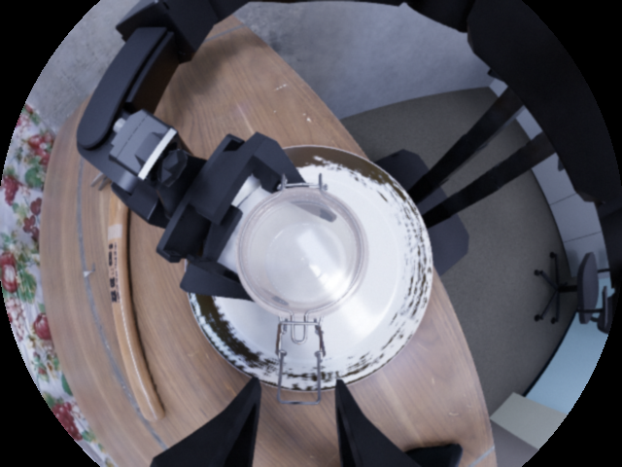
- How far is the hammer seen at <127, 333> from the end effector fingertips?
- about 23.5 cm
- Which way is the clear container seen at <319, 241> from the gripper, left or right?
- right
- Before approaching pixel <143, 251>, how far must I move horizontally and vertically to be lined up?
- 21.3 cm left and 2.4 cm up
- Robot, is pixel <201, 277> under 6 cm from your finger tips?
- nope
- Which way must you shift to be aligned with pixel <353, 165>: left or right?
- right
